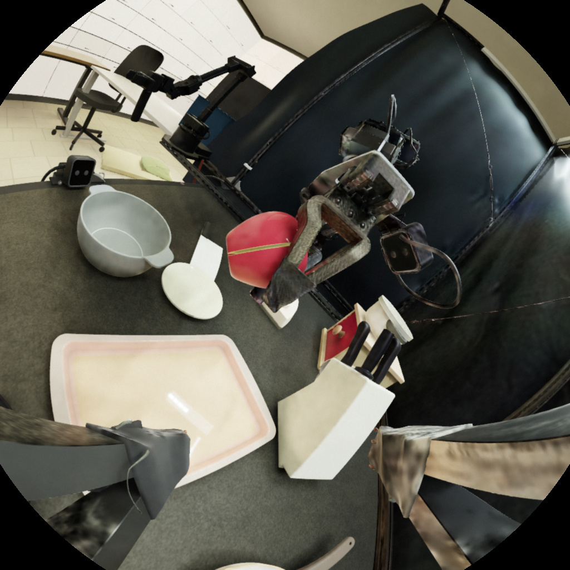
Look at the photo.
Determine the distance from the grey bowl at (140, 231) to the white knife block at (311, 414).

0.330 metres

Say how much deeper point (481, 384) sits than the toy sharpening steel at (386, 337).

0.076 metres

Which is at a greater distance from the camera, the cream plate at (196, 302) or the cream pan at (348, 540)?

The cream plate

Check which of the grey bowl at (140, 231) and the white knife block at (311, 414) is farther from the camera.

The grey bowl

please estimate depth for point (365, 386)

0.206 metres

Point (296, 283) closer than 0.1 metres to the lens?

No

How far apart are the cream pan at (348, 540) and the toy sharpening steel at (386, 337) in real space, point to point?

0.250 metres

